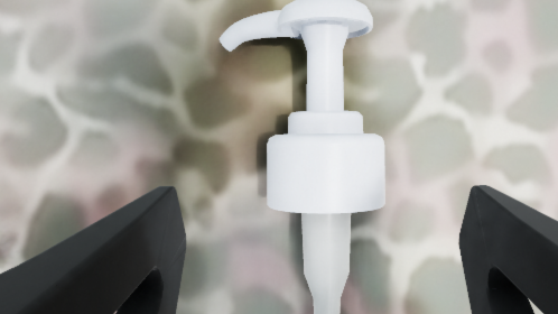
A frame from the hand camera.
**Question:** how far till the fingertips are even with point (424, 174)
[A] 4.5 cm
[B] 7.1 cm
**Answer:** A

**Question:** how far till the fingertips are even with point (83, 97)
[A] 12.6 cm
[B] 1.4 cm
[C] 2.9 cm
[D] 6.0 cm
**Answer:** D

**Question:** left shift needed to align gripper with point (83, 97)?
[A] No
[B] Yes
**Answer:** B

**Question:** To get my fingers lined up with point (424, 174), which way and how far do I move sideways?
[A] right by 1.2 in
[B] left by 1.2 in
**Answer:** A

